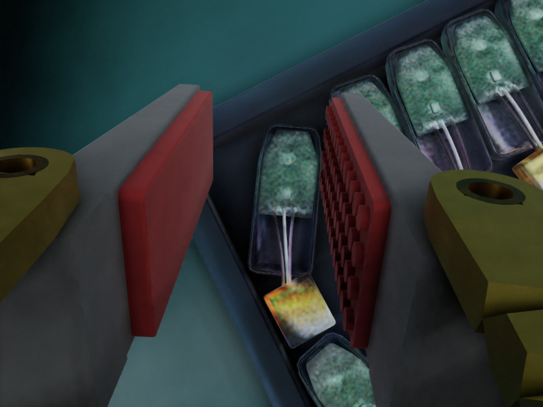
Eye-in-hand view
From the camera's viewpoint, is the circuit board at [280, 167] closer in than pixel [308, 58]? yes
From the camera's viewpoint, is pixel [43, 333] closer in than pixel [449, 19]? yes
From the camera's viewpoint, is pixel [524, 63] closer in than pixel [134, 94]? yes
